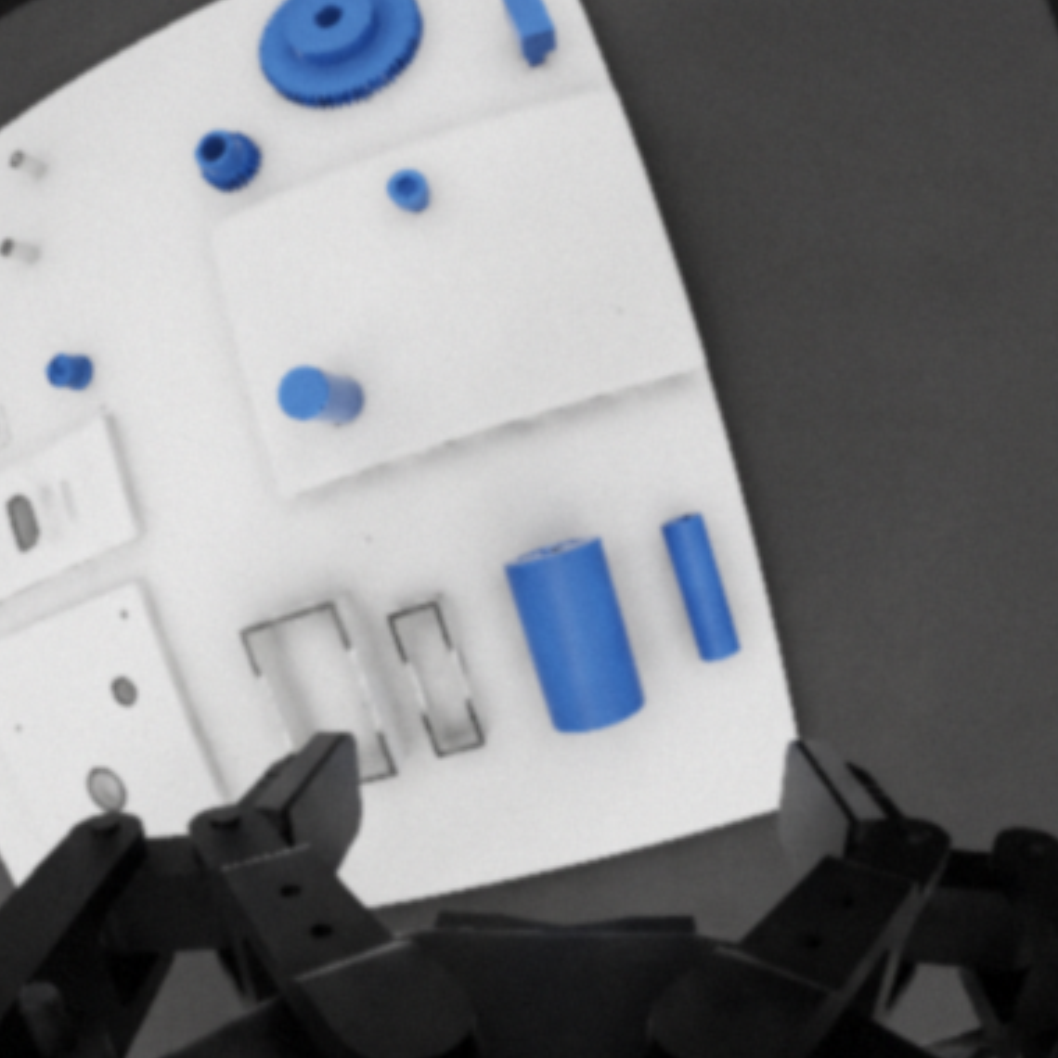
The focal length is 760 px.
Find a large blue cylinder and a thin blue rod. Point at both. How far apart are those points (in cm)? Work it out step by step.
Large blue cylinder: pixel (561, 574), depth ≈ 22.9 cm
Thin blue rod: pixel (719, 627), depth ≈ 25.1 cm
Offset across the image ≈ 5.6 cm
Depth offset = 25.1 − 22.9 = 2.2 cm
Total distance = √(offset across the image² + depth offset²) = √(5.6² + 2.2²) = 6.0 cm
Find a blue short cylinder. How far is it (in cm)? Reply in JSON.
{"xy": [329, 391], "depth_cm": 20.2}
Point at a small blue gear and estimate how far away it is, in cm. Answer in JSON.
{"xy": [215, 154], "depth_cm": 21.8}
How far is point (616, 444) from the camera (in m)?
0.25
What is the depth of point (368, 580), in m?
0.26
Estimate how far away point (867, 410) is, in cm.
25.3
